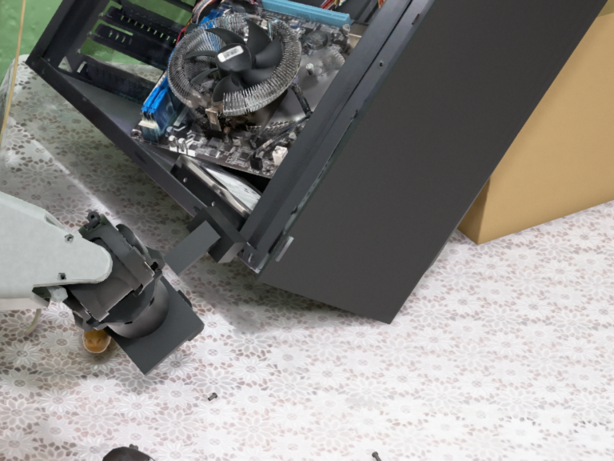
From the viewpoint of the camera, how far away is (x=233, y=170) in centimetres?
224.7

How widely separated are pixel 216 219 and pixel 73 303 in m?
0.179

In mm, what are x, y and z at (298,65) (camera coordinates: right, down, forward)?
(-7, -147, 2076)

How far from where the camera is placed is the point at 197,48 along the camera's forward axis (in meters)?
2.125

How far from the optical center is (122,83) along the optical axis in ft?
7.482

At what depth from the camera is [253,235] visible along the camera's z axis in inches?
77.99

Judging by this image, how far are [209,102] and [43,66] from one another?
180 millimetres

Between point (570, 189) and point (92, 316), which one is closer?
point (92, 316)

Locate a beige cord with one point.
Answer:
(17, 50)

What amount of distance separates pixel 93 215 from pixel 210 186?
0.236 meters

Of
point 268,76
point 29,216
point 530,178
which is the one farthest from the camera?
point 530,178

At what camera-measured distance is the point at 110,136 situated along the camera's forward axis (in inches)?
82.56

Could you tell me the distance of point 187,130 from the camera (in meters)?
2.131

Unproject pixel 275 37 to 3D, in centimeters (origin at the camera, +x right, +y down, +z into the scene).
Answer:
(-2.8, -17.3, 209.3)

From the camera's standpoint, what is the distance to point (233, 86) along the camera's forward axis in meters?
2.065

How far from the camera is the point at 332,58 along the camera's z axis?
85.06 inches

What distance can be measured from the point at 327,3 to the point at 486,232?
26.5 centimetres

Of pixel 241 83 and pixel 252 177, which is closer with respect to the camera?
pixel 241 83
